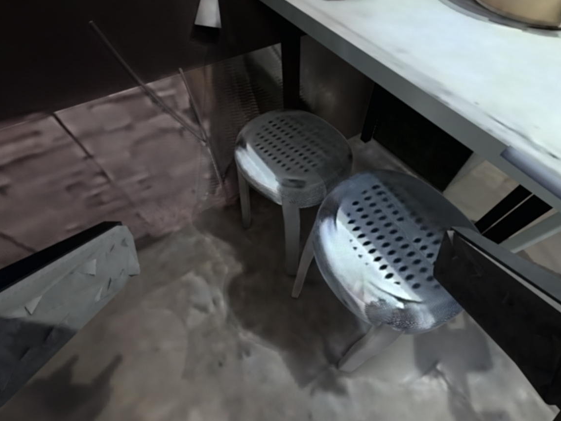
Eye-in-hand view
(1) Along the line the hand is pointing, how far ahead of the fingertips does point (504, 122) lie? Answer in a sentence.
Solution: Moving straight along its axis, the tool tip reaches the level of point (504, 122) after 23.6 centimetres.
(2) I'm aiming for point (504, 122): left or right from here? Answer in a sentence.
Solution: With the gripper as reference, point (504, 122) sits to the right.
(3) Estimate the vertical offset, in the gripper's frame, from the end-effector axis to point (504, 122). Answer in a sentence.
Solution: For the arm to point straight at point (504, 122), its up/down shift in the gripper's own frame is 3.2 centimetres up.
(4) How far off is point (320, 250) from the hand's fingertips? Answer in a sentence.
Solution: The distance separating point (320, 250) from the fingertips is 37.7 centimetres.
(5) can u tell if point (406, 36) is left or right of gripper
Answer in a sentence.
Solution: To grasp point (406, 36), the jaws have to slide right.
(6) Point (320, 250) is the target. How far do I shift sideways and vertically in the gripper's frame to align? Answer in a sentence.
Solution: Aligning the claw with point (320, 250) in the gripper's own frame takes 4.1 centimetres right and 17.3 centimetres down.
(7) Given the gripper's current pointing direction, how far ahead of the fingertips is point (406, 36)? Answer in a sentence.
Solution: The approach-axis offset between the TCP and point (406, 36) is 39.2 centimetres.
